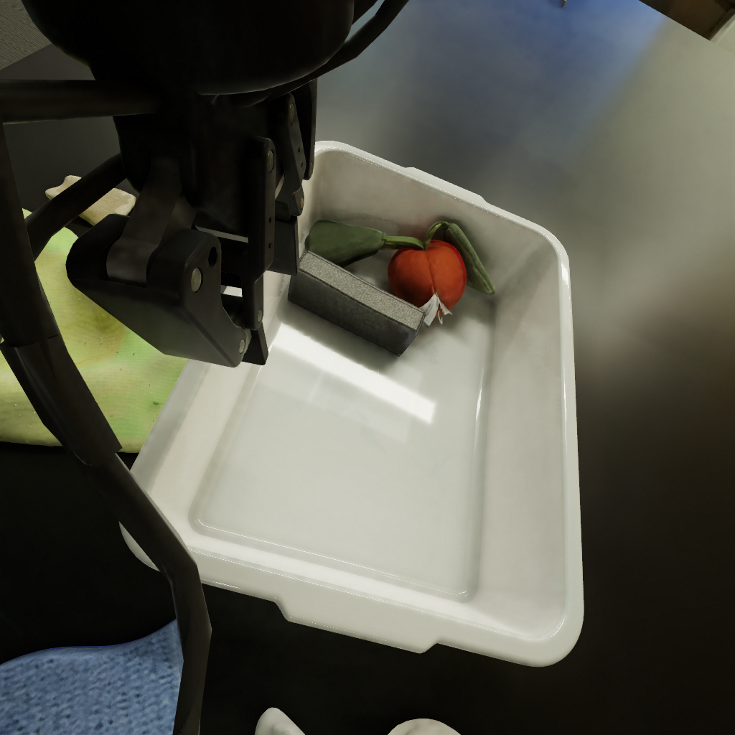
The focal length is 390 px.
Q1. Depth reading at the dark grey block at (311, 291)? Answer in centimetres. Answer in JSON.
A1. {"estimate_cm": 35.7}

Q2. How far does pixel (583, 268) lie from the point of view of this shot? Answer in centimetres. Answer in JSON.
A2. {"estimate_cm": 54.8}

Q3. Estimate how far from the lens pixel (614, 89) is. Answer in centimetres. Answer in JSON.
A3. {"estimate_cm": 86.9}

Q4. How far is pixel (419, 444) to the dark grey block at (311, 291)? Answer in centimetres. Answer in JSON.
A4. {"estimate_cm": 17.1}

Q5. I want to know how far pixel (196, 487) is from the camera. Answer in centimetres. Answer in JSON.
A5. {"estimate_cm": 27.8}

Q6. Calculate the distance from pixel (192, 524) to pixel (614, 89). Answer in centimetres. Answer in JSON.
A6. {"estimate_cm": 115.4}

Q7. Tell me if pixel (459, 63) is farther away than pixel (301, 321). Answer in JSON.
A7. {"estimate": true}

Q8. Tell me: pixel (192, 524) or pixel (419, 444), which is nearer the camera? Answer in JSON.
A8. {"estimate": "pixel (192, 524)"}

